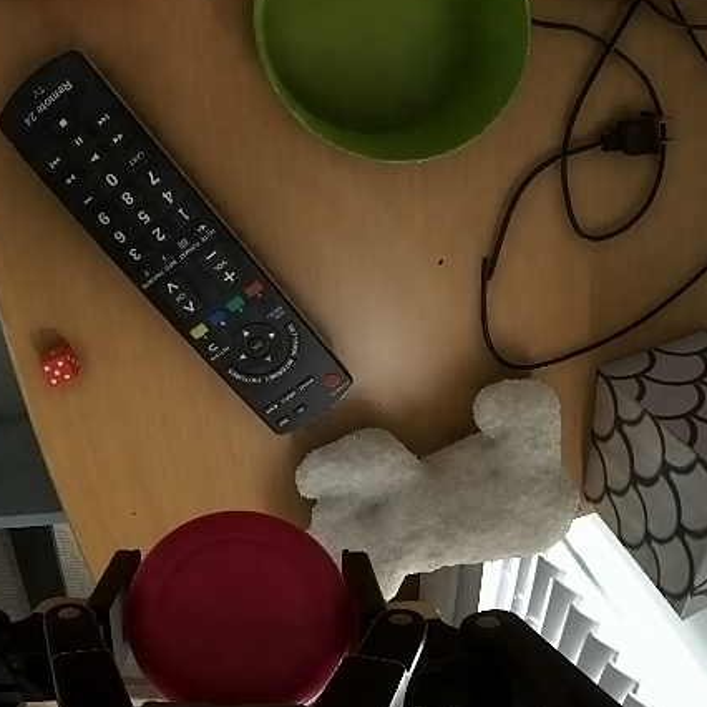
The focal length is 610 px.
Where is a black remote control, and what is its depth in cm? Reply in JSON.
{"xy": [82, 135], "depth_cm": 24.4}
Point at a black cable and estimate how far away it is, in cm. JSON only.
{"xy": [654, 141], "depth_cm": 28.2}
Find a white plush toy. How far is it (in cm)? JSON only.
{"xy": [379, 500], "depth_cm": 31.5}
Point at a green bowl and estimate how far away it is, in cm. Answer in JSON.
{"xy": [443, 17], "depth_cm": 26.6}
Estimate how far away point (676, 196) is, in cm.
31.3
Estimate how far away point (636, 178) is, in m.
0.306
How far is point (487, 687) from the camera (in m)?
0.105
